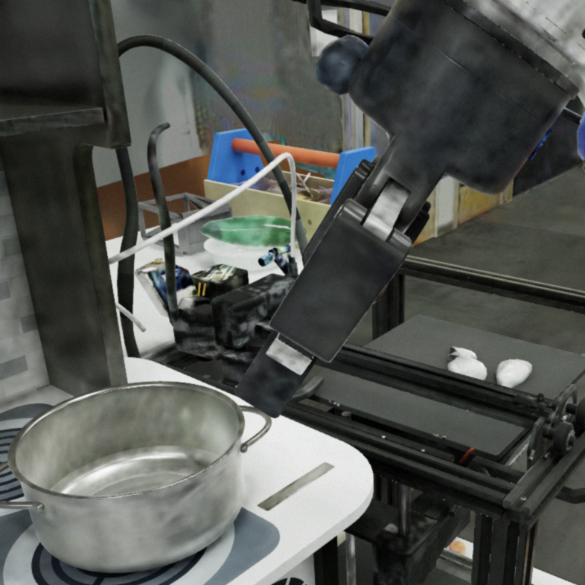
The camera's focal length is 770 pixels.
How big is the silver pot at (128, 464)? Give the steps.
Real size ≈ 12.6 cm
Opposite edges: (23, 426), (235, 517)
Size in the image = sqrt((235 - 23)^2 + (517 - 426)^2) = 231 px
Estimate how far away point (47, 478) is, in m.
0.435
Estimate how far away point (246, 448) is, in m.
0.419
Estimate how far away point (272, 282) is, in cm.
70.9
